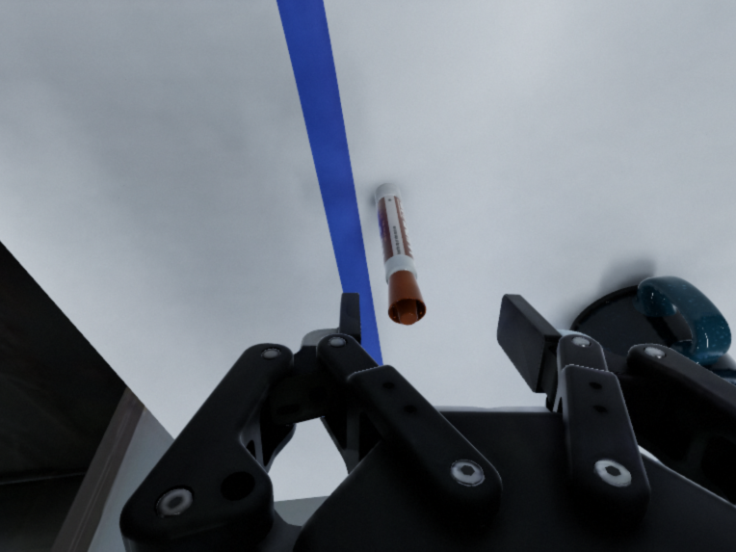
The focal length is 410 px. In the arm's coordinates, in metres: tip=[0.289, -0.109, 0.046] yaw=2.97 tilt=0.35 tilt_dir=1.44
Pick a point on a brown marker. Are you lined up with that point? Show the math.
Brown marker: pixel (390, 192)
Spot straight below the gripper: (395, 168)
Error right in the image: about -0.004 m
Error up in the image: about -0.011 m
Image right, in the arm's axes = (cos(yaw), sin(yaw)) = (cos(2.97), sin(2.97)) = (-0.985, 0.171)
Image up, in the arm's axes = (-sin(yaw), cos(yaw)) = (-0.171, -0.985)
Move = error right * image right + error up * image up = -0.004 * (-0.985, 0.171) + (-0.011) * (-0.171, -0.985) = (0.006, 0.010) m
Target = tip + move = (0.289, -0.109) + (0.006, 0.010) = (0.295, -0.099) m
Length of the move = sqrt(0.006^2 + 0.010^2) = 0.012 m
Lined up (within 0.02 m)? 0.012 < 0.02, so yes
